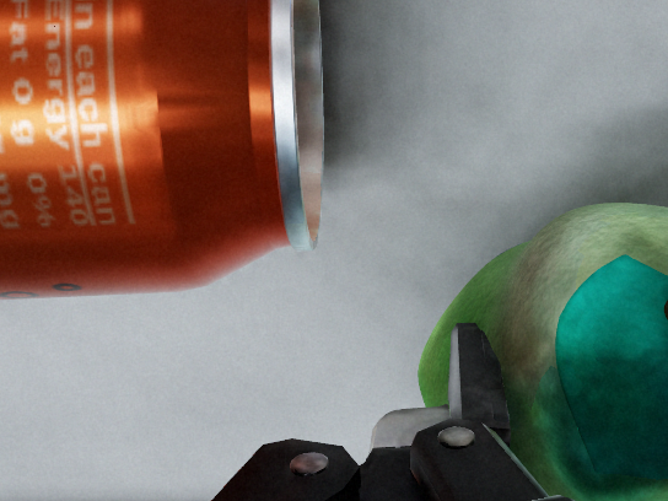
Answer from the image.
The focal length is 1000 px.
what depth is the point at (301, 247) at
15.0cm
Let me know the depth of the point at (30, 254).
13.8cm
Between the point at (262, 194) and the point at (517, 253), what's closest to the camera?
The point at (262, 194)
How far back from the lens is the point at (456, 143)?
19.8cm
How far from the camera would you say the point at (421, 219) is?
20.8cm
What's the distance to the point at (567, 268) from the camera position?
13.7cm
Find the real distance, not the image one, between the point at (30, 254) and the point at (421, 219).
9.2cm
